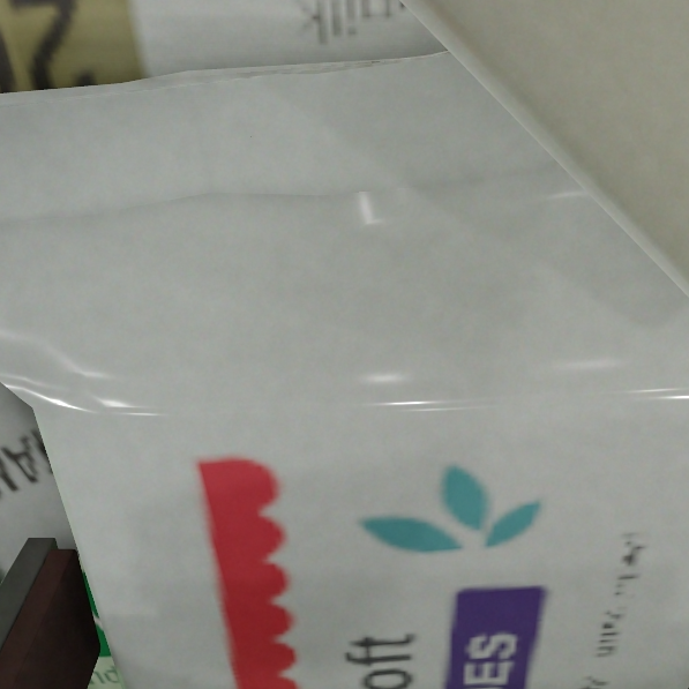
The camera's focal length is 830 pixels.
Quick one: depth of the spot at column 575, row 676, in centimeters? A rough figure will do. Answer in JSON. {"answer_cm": 10}
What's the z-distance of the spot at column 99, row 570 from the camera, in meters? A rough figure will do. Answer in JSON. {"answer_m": 0.09}
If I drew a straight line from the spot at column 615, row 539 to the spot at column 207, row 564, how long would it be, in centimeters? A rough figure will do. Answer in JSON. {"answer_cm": 4}
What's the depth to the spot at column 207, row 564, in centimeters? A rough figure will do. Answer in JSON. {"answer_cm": 8}
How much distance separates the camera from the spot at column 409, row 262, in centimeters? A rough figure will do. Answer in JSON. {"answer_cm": 7}
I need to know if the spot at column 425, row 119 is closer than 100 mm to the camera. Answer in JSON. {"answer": true}
